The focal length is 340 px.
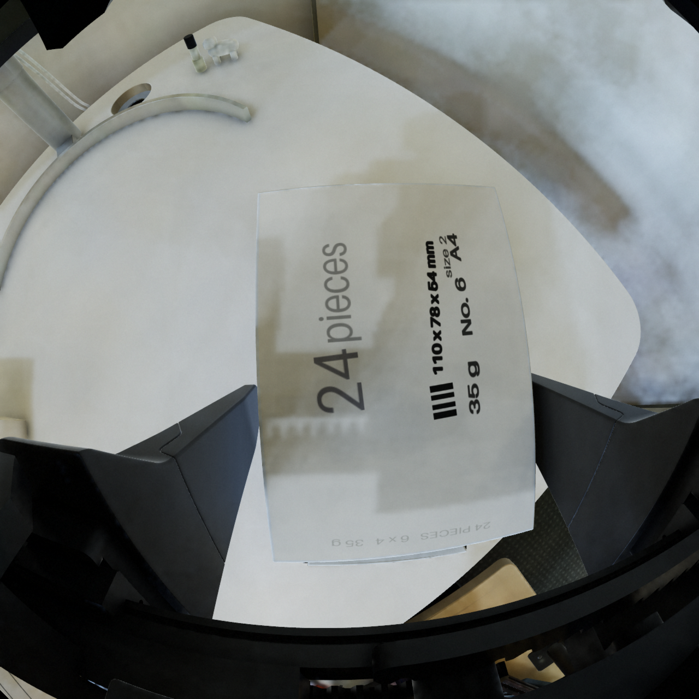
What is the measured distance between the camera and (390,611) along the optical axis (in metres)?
0.217

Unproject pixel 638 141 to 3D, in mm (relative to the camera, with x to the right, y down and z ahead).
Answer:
(359, -258, 250)

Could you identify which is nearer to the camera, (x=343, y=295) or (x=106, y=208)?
(x=343, y=295)

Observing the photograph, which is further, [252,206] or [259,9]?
[259,9]

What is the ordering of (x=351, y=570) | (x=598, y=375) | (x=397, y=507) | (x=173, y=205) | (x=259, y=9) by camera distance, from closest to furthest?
(x=397, y=507) < (x=351, y=570) < (x=598, y=375) < (x=173, y=205) < (x=259, y=9)

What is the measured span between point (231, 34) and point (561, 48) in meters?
0.444

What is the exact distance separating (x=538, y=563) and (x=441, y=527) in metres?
1.500

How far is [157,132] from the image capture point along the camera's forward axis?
28.3 centimetres

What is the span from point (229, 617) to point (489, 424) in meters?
0.287

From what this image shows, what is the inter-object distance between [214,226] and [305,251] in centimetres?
21.6

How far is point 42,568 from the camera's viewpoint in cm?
3.1

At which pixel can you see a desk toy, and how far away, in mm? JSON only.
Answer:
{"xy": [221, 48], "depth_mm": 276}

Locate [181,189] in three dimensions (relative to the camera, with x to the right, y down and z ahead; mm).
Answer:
(-161, -153, 269)

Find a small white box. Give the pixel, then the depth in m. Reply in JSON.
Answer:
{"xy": [425, 303], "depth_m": 0.089}

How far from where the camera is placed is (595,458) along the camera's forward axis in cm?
6.5

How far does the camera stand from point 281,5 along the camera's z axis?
380 millimetres

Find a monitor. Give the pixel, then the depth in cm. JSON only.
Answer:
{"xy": [57, 135], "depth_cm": 24.8}

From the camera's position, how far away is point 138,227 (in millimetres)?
264

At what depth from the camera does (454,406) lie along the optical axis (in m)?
0.086

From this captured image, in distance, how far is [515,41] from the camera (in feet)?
0.885
